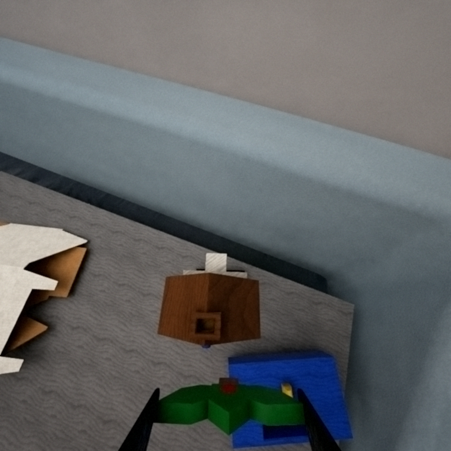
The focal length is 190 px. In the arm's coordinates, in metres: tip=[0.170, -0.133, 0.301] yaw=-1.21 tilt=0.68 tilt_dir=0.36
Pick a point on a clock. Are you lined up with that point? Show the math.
Clock: at (200, 306)
Where the gripper would land, going straight down: (225, 322)
Offset right in the picture: about -0.021 m
Offset up in the picture: about 0.036 m
Picture right, in the arm's axes = (cos(yaw), sin(yaw)) = (cos(-1.21), sin(-1.21)) = (0.353, -0.936)
Picture up, in the arm's axes = (-sin(yaw), cos(yaw)) = (0.936, 0.353)
Move = offset right * picture right + offset up * picture up = -0.021 * (0.353, -0.936) + 0.036 * (0.936, 0.353) = (0.026, 0.032) m
Target = tip + move = (0.170, -0.133) + (0.026, 0.032) = (0.196, -0.101) m
Length of the move = sqrt(0.026^2 + 0.032^2) = 0.041 m
Lined up (within 0.02 m)? 0.041 >= 0.02, so no
